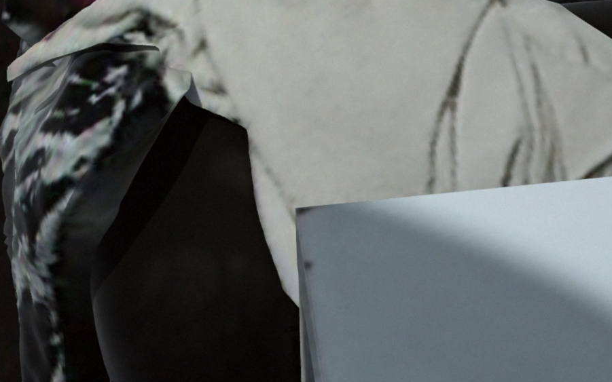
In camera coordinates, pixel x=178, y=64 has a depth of 89.2 cm.
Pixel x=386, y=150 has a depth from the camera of 82.7 cm.
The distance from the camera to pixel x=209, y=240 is 86.1 cm.
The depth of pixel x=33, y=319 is 98.1 cm.
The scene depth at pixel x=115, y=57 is 90.8 cm.
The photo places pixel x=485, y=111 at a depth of 85.6 cm.
